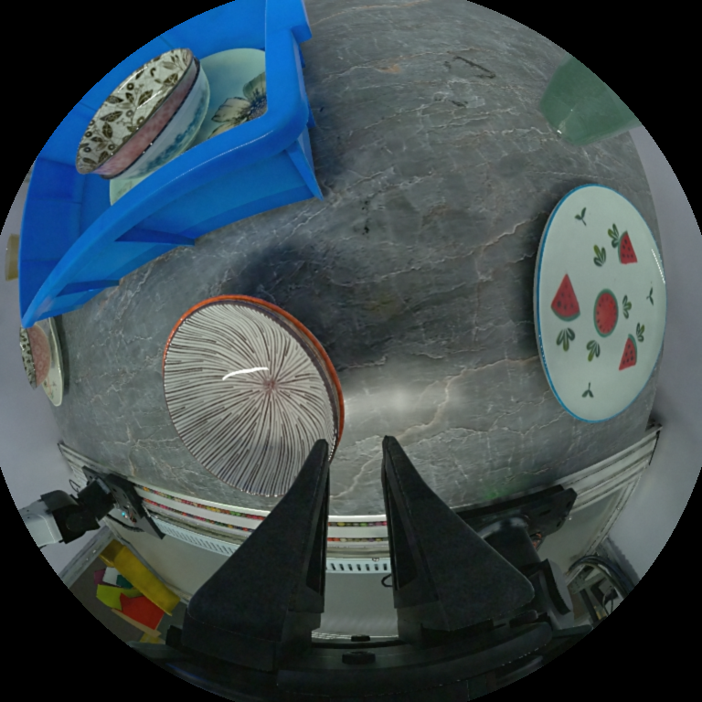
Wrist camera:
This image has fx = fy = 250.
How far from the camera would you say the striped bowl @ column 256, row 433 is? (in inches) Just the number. 6.4
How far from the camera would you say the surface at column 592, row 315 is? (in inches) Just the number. 5.5
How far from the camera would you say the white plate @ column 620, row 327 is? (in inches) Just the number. 5.4
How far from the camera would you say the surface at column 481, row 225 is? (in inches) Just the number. 5.7
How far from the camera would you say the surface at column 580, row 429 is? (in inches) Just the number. 6.6
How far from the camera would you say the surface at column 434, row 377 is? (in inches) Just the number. 6.8
